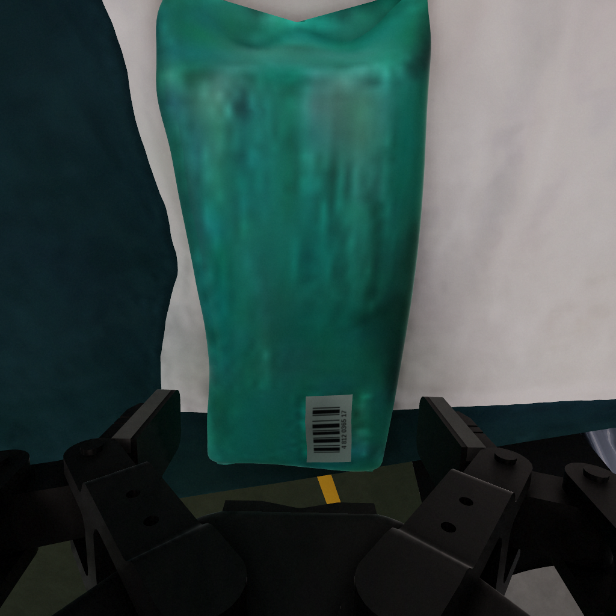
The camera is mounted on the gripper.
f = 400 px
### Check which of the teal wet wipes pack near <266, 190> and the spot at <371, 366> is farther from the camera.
The spot at <371, 366>.

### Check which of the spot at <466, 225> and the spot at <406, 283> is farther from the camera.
The spot at <466, 225>.

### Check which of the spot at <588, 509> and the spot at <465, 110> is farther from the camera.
The spot at <465, 110>.

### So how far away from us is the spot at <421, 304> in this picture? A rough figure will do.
Roughly 0.20 meters.

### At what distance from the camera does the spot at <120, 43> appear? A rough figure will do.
Roughly 0.16 meters.

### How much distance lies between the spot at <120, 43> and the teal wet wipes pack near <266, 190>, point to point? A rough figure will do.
Roughly 0.09 meters.

